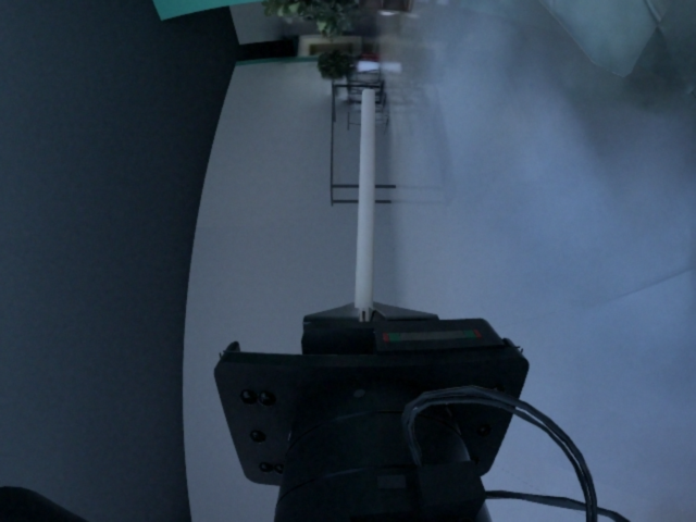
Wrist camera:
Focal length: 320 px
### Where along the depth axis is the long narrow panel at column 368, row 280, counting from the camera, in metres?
Somewhere near 0.152 m.

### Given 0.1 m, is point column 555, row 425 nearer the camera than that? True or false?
true

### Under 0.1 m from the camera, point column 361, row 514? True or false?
true

